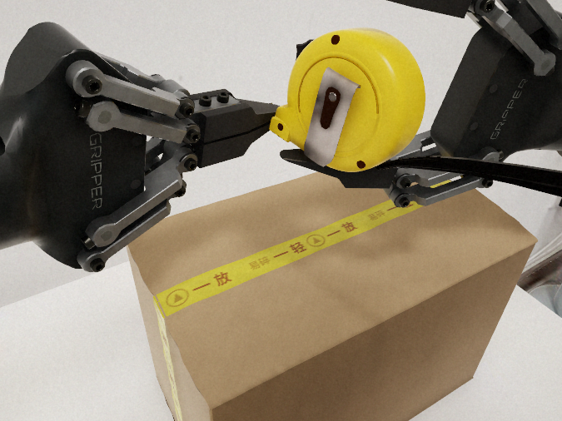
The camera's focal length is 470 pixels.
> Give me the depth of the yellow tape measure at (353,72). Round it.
19 centimetres
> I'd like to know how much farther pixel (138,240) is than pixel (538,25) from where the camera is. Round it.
12 centimetres
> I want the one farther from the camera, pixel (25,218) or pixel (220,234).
pixel (220,234)
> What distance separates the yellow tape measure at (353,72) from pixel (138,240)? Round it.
20 centimetres
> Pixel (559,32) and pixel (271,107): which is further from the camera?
pixel (271,107)
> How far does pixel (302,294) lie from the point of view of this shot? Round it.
29 centimetres
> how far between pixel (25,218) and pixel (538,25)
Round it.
22 centimetres
